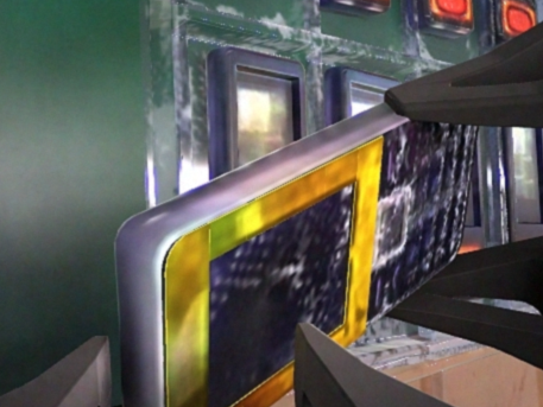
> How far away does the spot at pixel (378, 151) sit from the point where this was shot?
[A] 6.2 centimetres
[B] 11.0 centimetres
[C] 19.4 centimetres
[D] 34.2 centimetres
[C] 19.4 centimetres
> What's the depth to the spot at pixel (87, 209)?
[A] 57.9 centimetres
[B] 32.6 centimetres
[B] 32.6 centimetres
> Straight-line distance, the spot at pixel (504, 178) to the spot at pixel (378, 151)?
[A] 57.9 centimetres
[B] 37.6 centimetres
[B] 37.6 centimetres
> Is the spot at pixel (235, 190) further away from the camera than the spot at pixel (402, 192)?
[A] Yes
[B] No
[B] No
